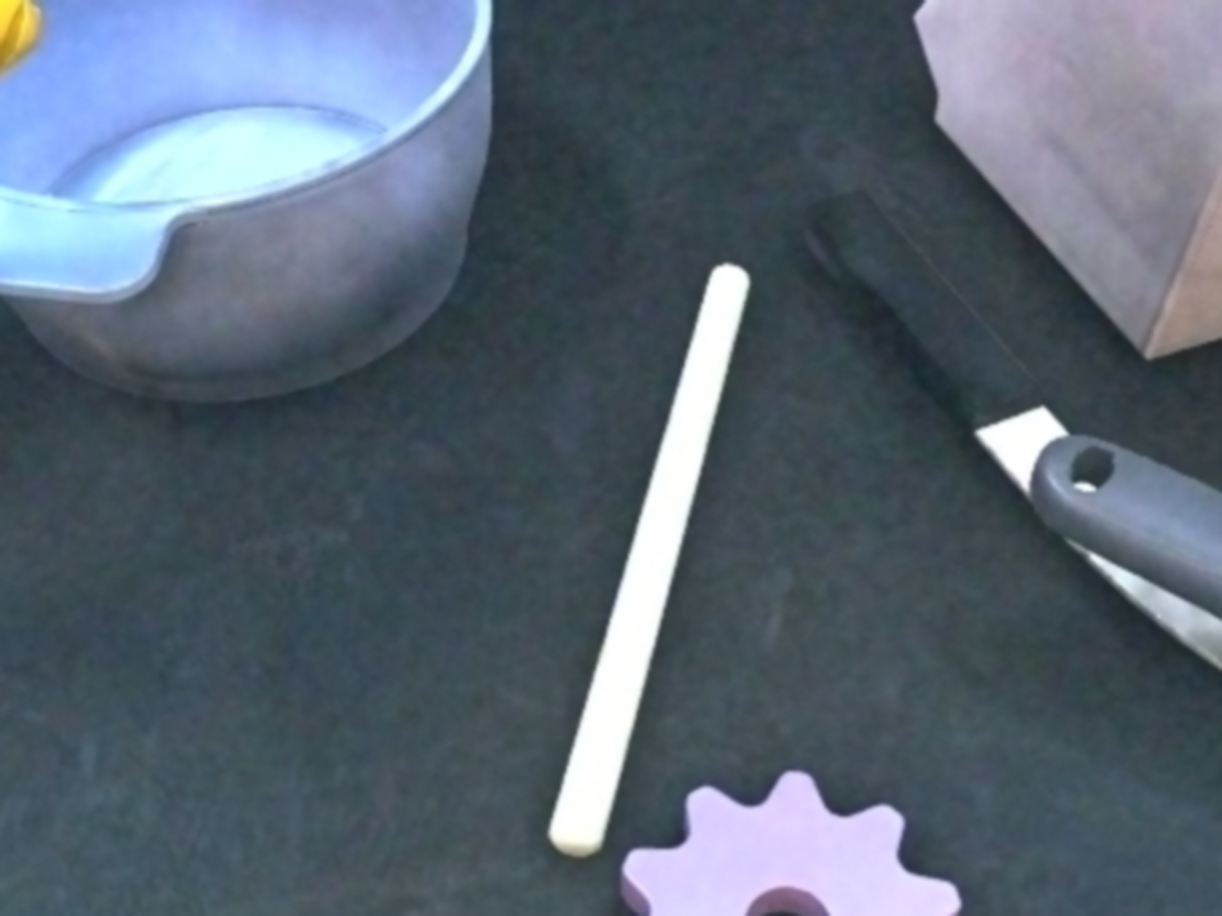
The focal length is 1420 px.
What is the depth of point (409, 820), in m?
0.232
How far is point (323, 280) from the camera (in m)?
0.263
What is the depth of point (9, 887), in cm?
22.3
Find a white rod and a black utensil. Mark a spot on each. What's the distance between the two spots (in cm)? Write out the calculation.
White rod: at (594, 777), depth ≈ 22.8 cm
Black utensil: at (901, 312), depth ≈ 29.4 cm
Gap across the image ≈ 10.6 cm
Depth gap = 29.4 − 22.8 = 6.6 cm
Distance = √(gap across the image² + depth gap²) = √(10.6² + 6.6²) = 12.5 cm
